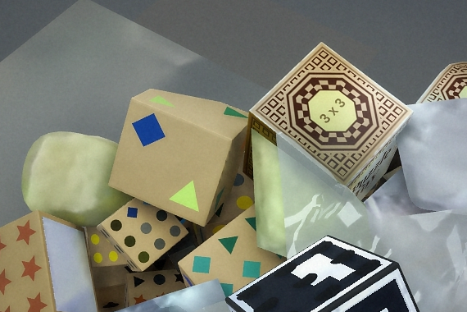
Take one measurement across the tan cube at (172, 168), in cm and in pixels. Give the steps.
True size ≈ 7.0 cm
Edge pixels: (160, 208), (196, 97)
Apparent size = √((196 − 160)² + (208 − 97)²) = 117 px
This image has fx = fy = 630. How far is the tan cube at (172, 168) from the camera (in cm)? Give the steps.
Depth = focal length × true size / apparent size = 630 × 7.0 / 117 = 37.7 cm
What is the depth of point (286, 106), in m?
0.334
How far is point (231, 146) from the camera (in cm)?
34.0
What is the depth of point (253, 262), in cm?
33.4
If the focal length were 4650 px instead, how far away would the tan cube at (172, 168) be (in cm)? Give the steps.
Depth = focal length × true size / apparent size = 4650 × 7.0 / 117 = 278.2 cm
